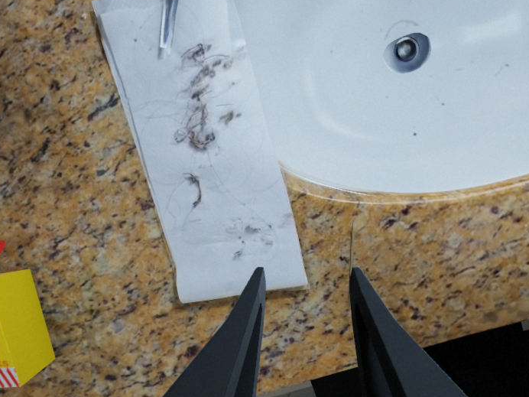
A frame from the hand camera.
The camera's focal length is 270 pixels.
### How much left-right adjustment before the fingers are lined up with the metal tweezers (centimeters)?
left 8.9 centimeters

### how far forward along the approach axis is the metal tweezers relative to the finger tips
I need it in centimeters.
roughly 13.8 centimeters

### From the tips of the fingers, how far forward along the approach axis is point (438, 165) (centimeters)?
roughly 15.1 centimeters

